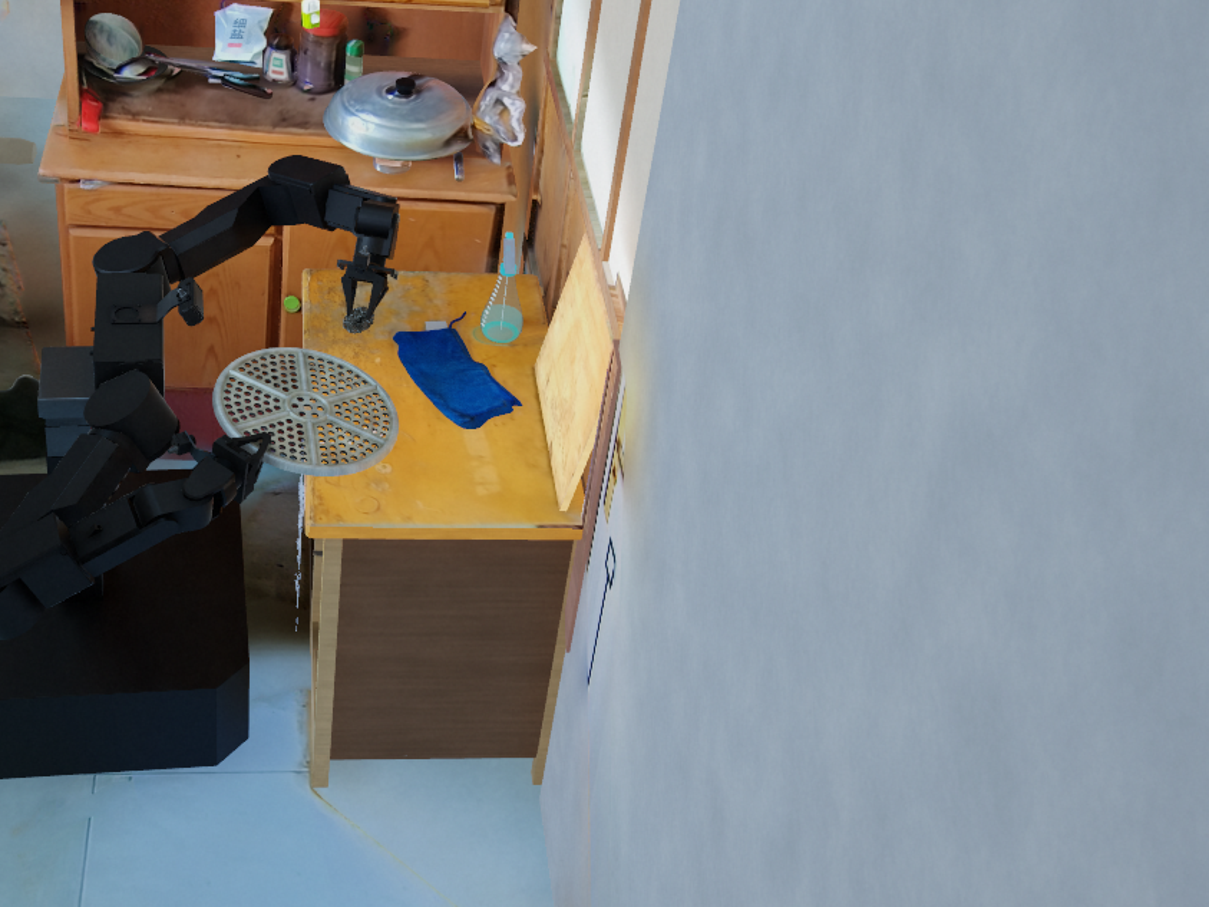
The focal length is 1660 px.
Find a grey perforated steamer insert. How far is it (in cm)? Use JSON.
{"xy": [284, 405], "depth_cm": 270.4}
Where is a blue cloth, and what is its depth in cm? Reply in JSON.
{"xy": [445, 389], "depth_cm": 296.1}
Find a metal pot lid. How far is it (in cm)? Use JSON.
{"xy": [377, 118], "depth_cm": 340.5}
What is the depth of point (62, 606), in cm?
307.1
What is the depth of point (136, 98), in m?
3.511
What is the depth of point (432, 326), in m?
3.122
